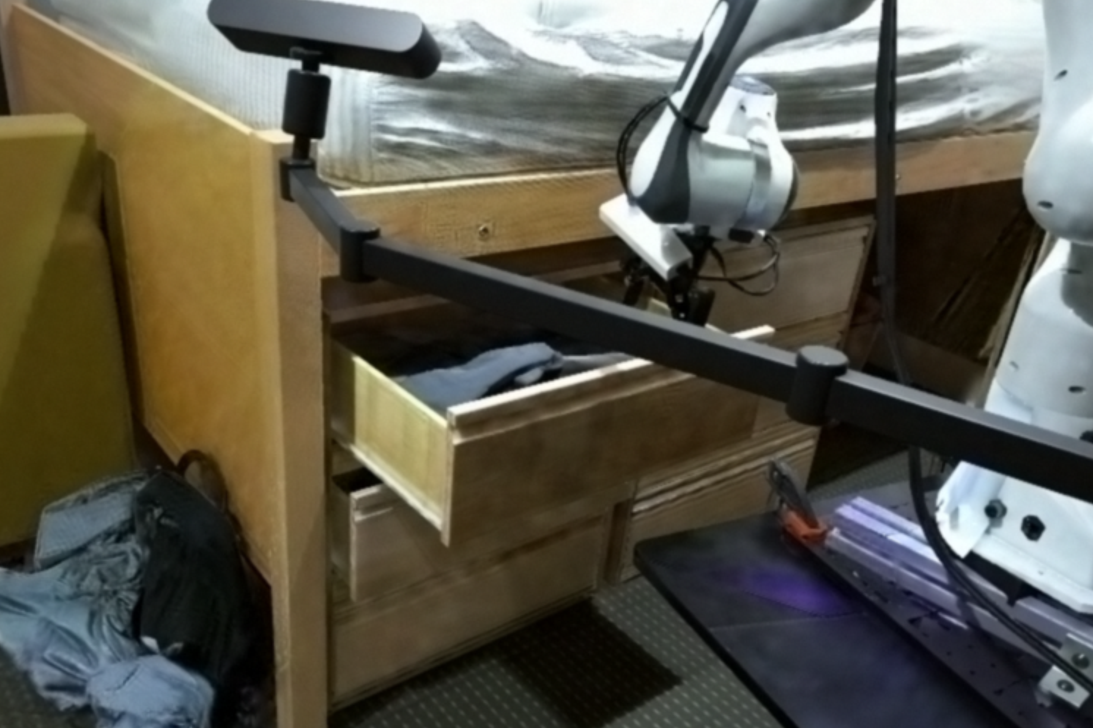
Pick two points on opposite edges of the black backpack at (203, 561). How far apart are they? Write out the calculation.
Physical span ≈ 45.7 cm
Endpoints: (197, 449), (212, 717)
Apparent span = √((212 - 197)² + (717 - 449)²) = 268 px
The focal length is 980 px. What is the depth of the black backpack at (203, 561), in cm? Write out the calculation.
Depth = focal length × physical span / apparent span = 980 × 45.7 / 268 = 167.1 cm
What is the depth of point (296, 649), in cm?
152.9
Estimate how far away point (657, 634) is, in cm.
200.8
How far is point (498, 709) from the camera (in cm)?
178.1
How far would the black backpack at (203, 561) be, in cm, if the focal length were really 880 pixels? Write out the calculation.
Depth = focal length × physical span / apparent span = 880 × 45.7 / 268 = 150.1 cm
